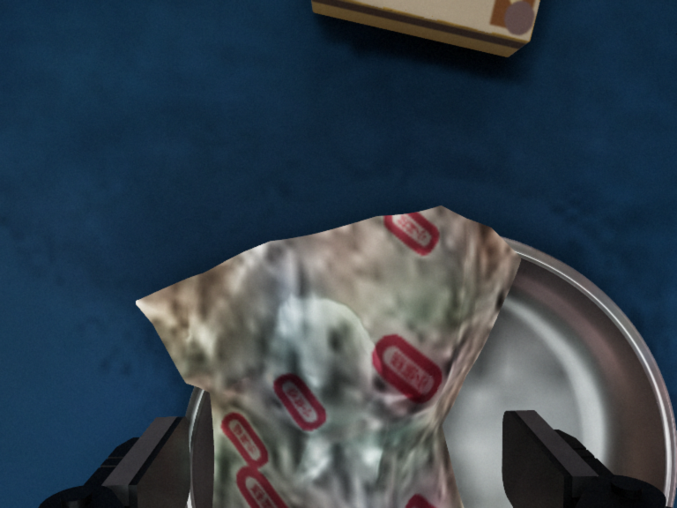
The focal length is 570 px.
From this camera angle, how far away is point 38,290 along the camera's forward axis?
0.167m

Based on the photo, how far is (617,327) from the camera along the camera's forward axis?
15.0 cm

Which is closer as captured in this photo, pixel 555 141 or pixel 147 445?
pixel 147 445

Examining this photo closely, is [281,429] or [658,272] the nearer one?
[281,429]

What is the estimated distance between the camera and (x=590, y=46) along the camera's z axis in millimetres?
159

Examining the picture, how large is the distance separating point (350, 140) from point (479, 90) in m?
0.039

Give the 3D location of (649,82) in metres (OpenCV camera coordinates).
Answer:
(0.088, -0.048, 0.160)

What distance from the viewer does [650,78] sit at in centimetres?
16.0

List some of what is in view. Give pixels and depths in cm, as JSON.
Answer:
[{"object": "snack bag", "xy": [303, 407], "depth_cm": 12.7}]

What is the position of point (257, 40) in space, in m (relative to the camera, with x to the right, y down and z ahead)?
(-0.022, -0.060, 0.158)

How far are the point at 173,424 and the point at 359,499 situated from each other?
0.046 meters

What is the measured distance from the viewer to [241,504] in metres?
0.143

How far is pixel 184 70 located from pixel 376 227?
0.242 feet

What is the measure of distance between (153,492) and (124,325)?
0.215ft

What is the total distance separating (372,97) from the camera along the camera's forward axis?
0.160 m

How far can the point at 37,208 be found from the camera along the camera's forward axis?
6.46 inches

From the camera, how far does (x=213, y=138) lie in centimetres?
16.2
